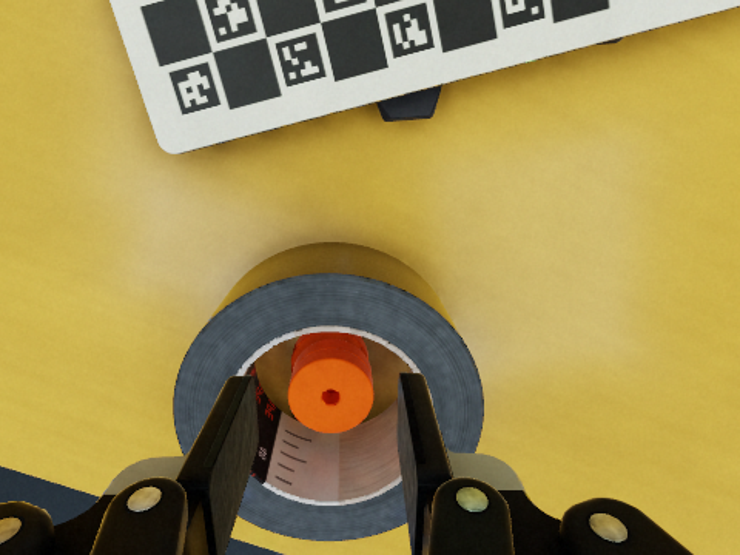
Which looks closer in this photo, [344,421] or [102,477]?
[344,421]

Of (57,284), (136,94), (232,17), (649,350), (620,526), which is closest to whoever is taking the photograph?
(620,526)

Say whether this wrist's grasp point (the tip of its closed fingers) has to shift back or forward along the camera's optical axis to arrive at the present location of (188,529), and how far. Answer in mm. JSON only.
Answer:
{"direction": "back", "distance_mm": 45}

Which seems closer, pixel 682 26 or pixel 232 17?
pixel 232 17

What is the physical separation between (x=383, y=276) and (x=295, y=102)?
0.235 ft

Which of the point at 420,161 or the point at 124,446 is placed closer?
the point at 420,161

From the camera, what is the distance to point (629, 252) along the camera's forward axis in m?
0.209

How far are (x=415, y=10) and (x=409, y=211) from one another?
0.249 feet

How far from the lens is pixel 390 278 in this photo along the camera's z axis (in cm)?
16.3

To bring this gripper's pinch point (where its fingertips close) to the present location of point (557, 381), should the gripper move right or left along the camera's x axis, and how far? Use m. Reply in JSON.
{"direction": "right", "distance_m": 0.104}

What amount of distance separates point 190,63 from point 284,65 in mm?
34

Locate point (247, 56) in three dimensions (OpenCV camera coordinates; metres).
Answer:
(-0.044, -0.079, 0.161)

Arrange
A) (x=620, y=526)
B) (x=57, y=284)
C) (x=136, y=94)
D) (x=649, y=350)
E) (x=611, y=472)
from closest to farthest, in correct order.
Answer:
(x=620, y=526), (x=136, y=94), (x=57, y=284), (x=649, y=350), (x=611, y=472)

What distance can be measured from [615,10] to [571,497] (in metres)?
0.232

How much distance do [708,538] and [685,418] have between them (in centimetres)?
8.6

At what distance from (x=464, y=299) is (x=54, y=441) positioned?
216 millimetres

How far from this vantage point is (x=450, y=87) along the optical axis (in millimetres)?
183

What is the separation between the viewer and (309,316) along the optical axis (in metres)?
0.156

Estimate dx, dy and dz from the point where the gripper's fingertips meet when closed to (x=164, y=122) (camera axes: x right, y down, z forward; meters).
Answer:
(-0.065, -0.091, 0.047)

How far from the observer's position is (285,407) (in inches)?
8.82

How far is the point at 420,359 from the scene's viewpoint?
16.4 centimetres

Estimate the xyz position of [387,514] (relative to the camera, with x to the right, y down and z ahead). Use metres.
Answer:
(0.007, 0.096, 0.184)

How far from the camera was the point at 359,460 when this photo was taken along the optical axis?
202 millimetres

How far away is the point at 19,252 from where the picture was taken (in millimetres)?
194

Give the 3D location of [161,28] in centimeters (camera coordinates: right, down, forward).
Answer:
(-7.4, -8.8, 15.7)

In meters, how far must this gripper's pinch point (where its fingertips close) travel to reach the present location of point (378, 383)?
0.107

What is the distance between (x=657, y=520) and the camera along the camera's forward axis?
258 mm
